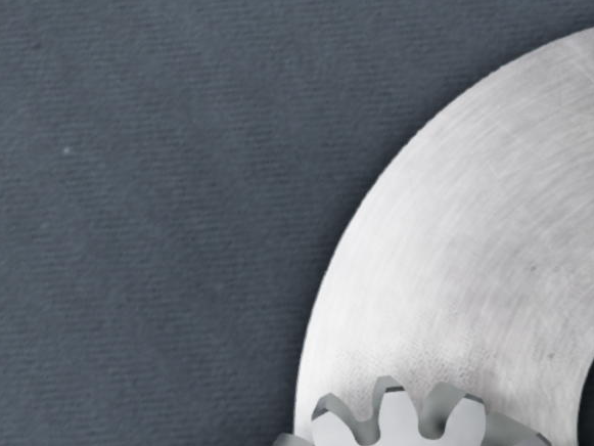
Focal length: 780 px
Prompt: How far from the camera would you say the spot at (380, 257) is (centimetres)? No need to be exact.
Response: Approx. 12 centimetres

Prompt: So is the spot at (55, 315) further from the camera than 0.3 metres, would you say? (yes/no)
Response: No

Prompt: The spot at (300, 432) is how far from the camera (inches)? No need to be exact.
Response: Approx. 5 inches

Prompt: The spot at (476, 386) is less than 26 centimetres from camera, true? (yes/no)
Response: Yes

